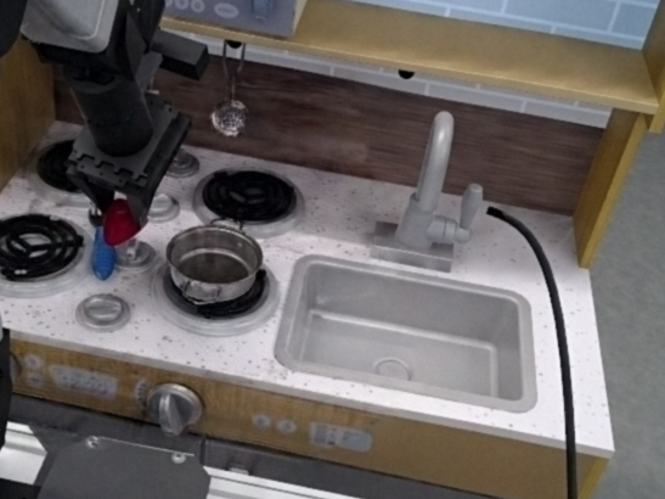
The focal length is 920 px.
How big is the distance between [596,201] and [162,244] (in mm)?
495

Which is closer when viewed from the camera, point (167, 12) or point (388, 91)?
point (167, 12)

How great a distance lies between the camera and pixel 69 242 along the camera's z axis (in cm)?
98.0

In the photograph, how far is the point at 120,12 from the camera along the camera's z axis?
2.289 ft

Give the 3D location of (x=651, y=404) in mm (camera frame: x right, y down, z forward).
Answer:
(616, 300, 1824)

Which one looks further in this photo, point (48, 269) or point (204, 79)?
point (204, 79)

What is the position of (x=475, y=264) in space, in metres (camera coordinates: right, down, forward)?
(0.164, 0.017, 1.071)

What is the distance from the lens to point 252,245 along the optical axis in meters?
0.967

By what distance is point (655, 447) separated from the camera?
1737mm

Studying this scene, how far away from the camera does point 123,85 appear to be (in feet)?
2.492

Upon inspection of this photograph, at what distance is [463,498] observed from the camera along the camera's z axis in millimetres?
943

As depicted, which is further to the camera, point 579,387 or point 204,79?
point 204,79

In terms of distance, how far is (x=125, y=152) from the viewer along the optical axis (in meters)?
0.837

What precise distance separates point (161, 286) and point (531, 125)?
18.91 inches

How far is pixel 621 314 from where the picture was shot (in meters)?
2.033

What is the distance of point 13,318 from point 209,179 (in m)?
0.312

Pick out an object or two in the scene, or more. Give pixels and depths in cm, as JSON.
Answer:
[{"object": "silver metal pot", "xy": [209, 256], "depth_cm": 98.3}, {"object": "tap spout", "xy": [433, 185], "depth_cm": 91.8}, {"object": "panel knob", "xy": [180, 405], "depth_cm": 90.4}, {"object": "silver hanging strainer", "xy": [229, 112], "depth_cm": 108.6}, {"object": "tap lever", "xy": [472, 194], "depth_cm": 100.9}]

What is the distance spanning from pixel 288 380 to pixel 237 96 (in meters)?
0.408
